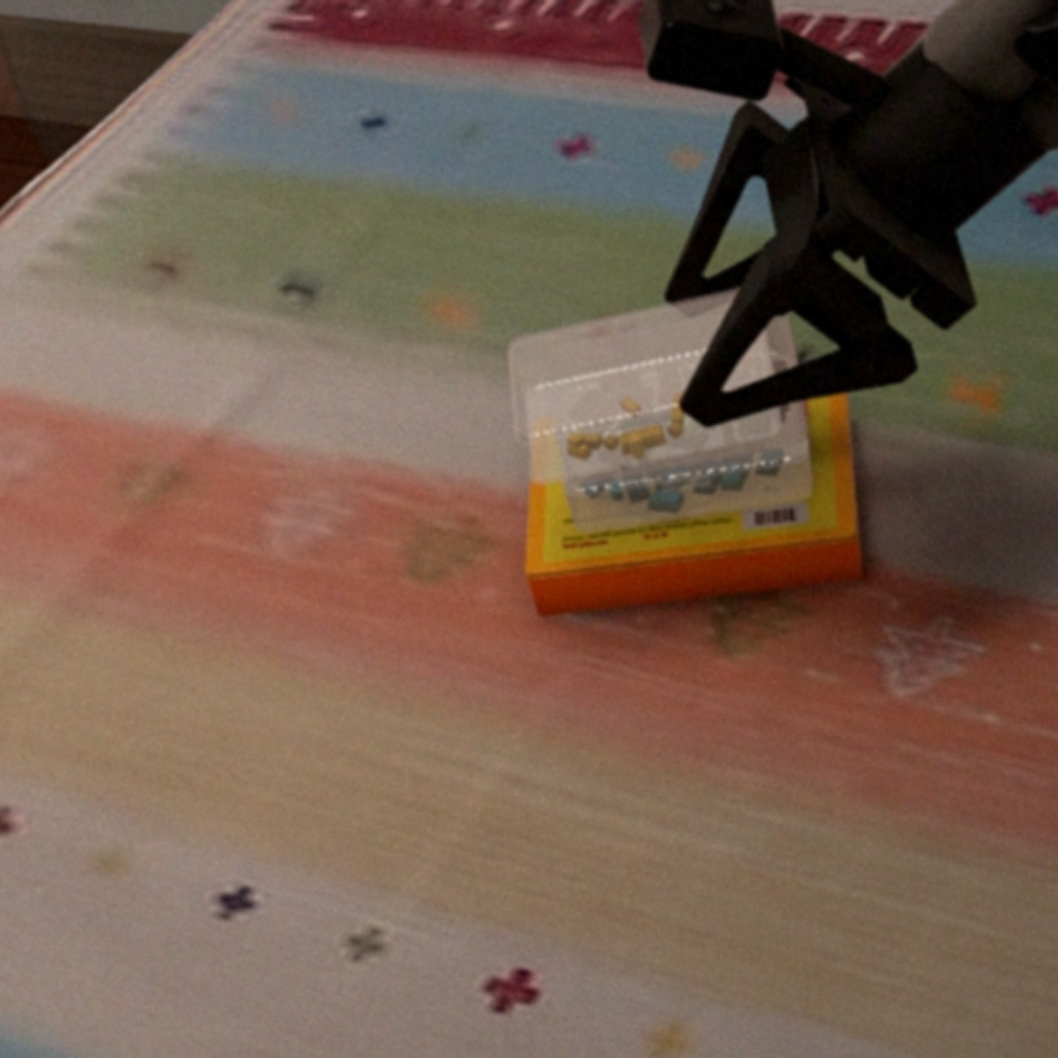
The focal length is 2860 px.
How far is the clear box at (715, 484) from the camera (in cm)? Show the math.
Real span ≈ 9.3 cm
Endpoints: (569, 509), (810, 469)
Apparent span = √((810 - 569)² + (509 - 469)²) = 244 px
Distance from the camera = focal length · real span / apparent span = 2860 · 9.3 / 244 = 109.0 cm
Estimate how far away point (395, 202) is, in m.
1.376
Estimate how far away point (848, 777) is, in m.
1.016
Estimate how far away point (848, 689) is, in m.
1.049
